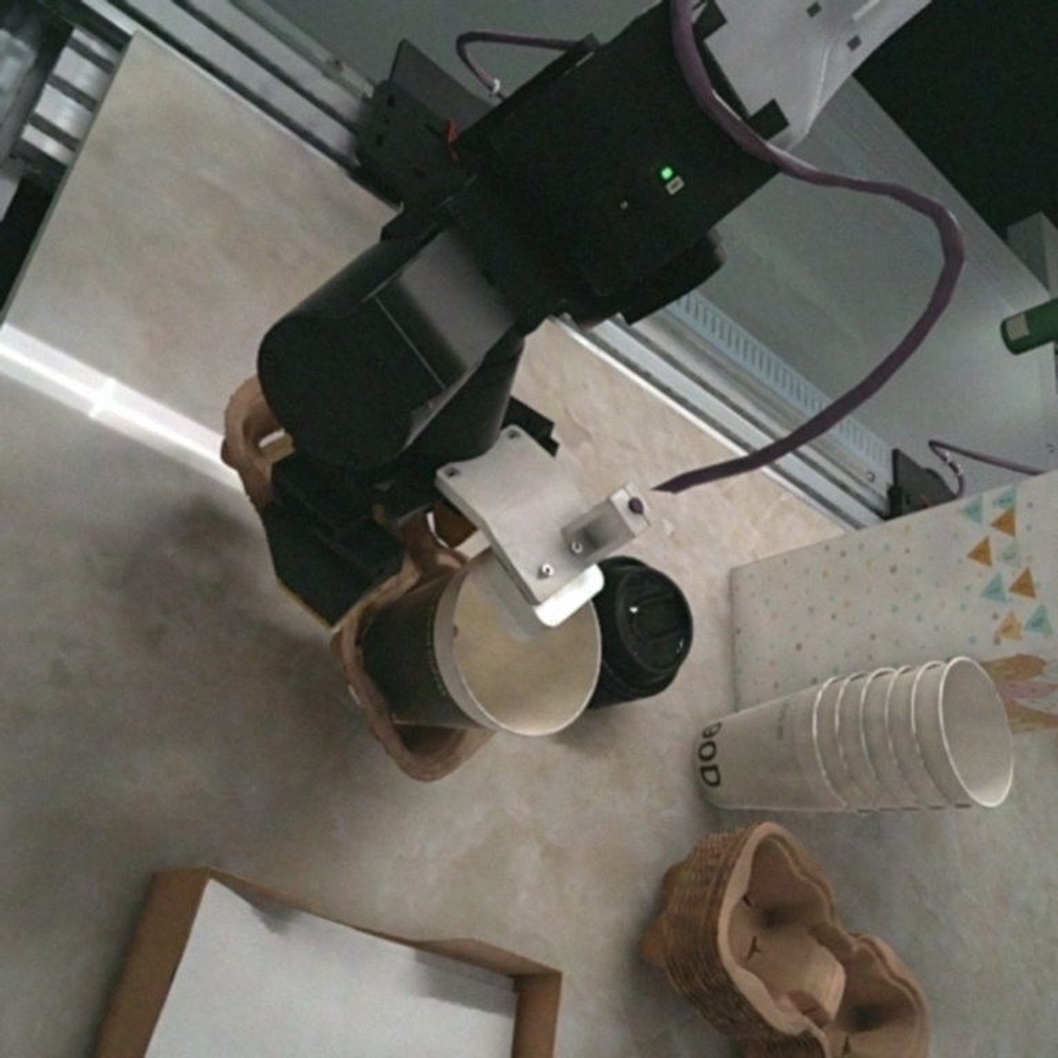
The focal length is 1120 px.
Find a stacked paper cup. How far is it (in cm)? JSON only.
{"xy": [958, 711], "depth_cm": 70.1}
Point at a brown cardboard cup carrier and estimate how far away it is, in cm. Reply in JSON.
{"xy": [672, 878], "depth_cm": 70.1}
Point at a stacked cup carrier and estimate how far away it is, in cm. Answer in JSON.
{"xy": [787, 930], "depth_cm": 69.4}
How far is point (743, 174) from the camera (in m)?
0.358
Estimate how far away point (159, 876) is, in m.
0.493
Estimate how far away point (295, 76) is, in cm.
69.4
